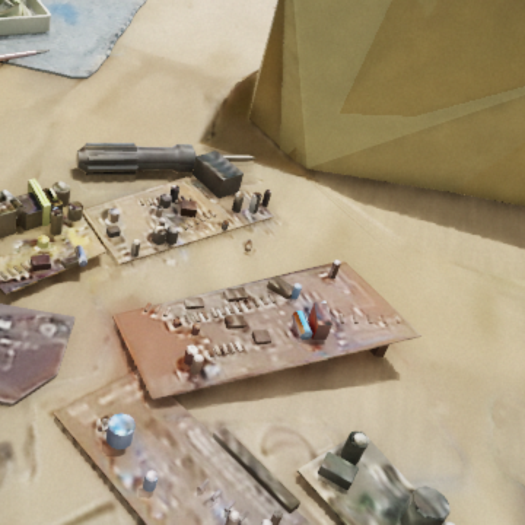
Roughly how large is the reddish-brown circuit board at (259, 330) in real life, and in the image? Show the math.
Physical size ~ 15.4 cm
Opposite edges: (132, 359), (387, 302)
Size in pixels = sqrt((387 - 132)**2 + (359 - 302)**2) = 261 px
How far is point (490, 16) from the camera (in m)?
0.518
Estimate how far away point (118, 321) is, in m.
0.435
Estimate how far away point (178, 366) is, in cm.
40.9
